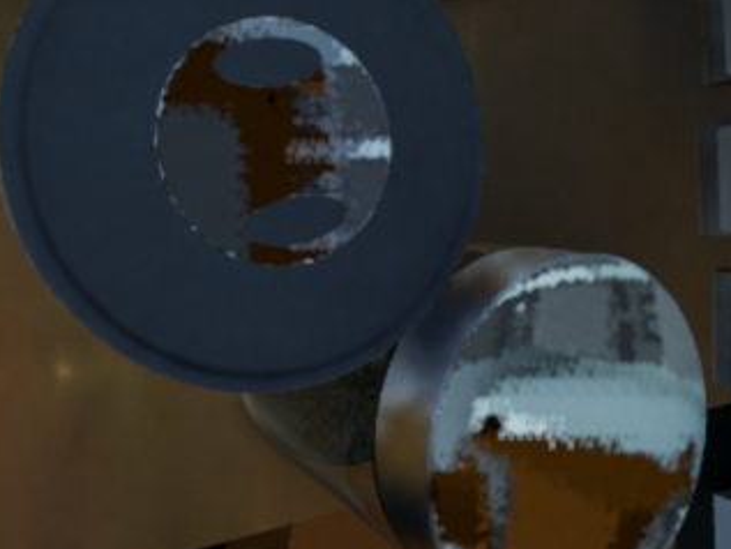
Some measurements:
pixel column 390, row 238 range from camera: 0.135 m
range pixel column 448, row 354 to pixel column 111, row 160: 0.069 m
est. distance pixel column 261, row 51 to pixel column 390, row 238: 0.042 m
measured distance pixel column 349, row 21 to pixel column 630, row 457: 0.110 m
